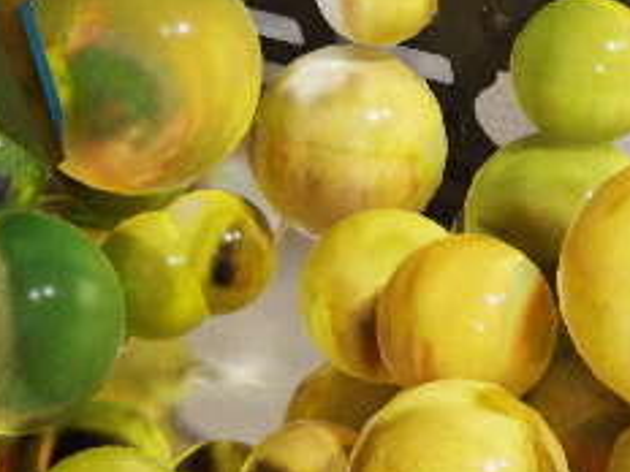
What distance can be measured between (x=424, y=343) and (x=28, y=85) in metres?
0.118

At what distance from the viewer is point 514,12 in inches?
15.62

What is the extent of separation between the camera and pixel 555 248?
0.371 metres

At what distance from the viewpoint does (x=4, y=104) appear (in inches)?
11.12

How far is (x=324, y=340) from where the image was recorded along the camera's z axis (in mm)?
388

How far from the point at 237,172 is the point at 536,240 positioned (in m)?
0.126

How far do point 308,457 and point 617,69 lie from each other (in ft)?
0.396

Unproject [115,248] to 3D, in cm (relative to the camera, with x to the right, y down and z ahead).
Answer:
(-5.7, 0.3, 42.2)

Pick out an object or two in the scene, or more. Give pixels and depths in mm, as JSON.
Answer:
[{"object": "large yellow green mandarin", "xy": [150, 25], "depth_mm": 281}]

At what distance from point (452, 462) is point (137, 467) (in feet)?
0.317

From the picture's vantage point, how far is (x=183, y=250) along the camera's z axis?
0.420 metres

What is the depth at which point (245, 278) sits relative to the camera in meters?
0.423

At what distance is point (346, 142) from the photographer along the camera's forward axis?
40.3 cm

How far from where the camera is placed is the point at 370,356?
38.3 cm

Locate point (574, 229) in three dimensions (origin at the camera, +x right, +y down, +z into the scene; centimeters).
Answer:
(5.7, -0.2, 32.4)
